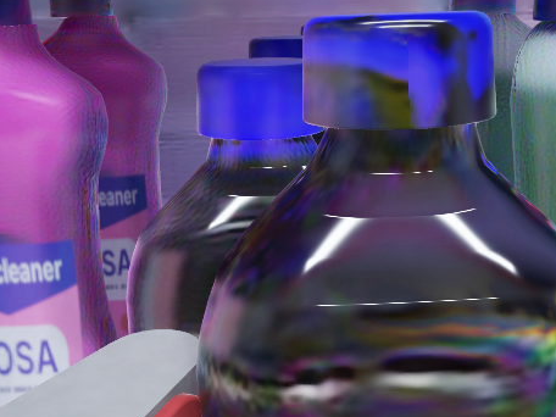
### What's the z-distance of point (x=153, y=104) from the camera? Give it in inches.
Depth: 18.5 inches.

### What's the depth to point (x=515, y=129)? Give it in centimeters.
It's 32.2 centimeters away.

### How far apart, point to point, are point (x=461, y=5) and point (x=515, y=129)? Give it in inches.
Around 4.2 inches.

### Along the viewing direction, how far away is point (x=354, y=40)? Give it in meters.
The depth is 0.134 meters.

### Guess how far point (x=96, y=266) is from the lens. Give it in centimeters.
37.0 centimeters.

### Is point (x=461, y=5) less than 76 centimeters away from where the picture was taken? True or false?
True.

